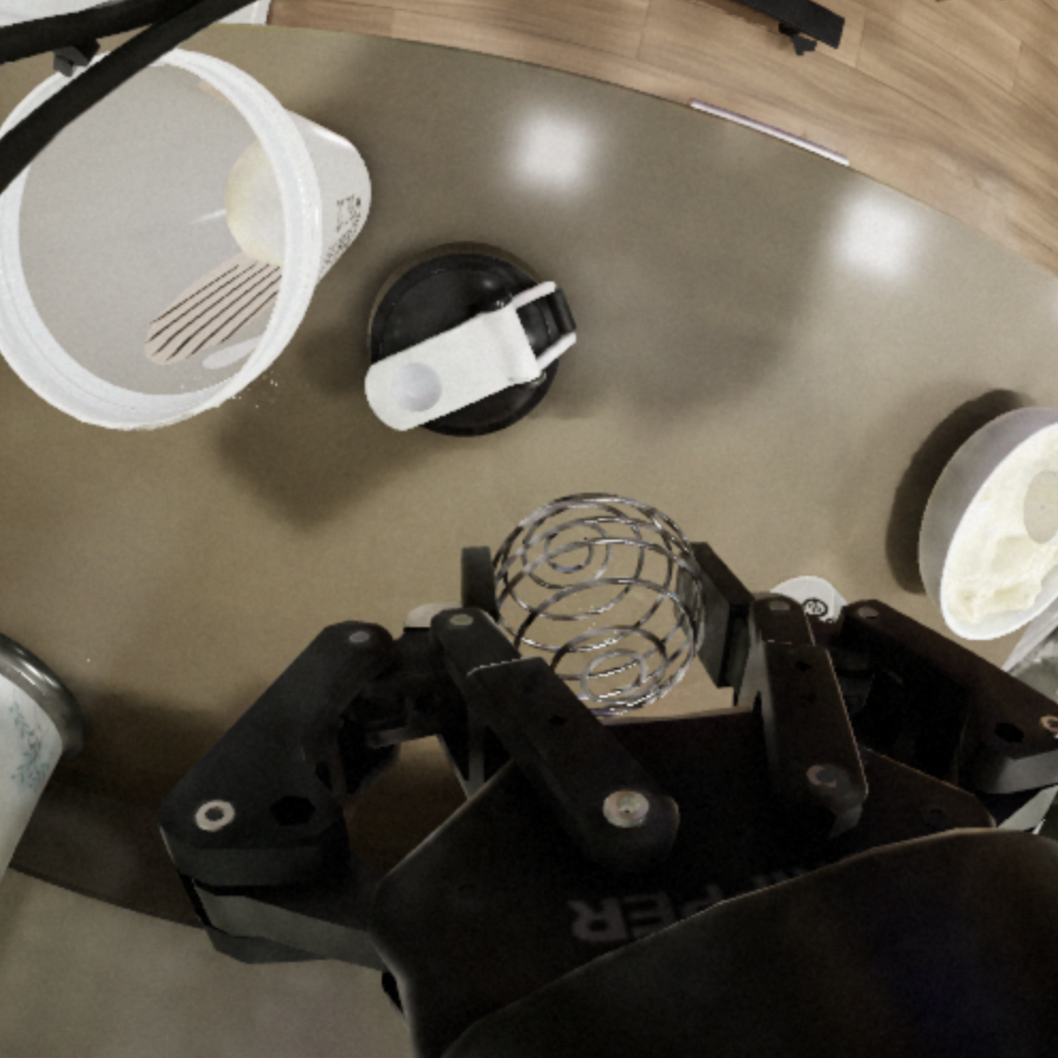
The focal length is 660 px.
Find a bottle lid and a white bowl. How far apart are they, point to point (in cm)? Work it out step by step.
Bottle lid: at (444, 363), depth ≈ 28.1 cm
White bowl: at (937, 517), depth ≈ 33.6 cm
Gap in the image plane ≈ 29.6 cm
Depth gap = 33.6 - 28.1 = 5.5 cm
Distance = sqrt(gap in the image plane^2 + depth gap^2) = sqrt(29.6^2 + 5.5^2) = 30.1 cm
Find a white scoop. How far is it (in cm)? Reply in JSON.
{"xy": [1052, 495], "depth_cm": 29.2}
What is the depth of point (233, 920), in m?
0.064
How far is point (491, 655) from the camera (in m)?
0.106
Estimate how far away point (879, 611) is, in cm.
11.7
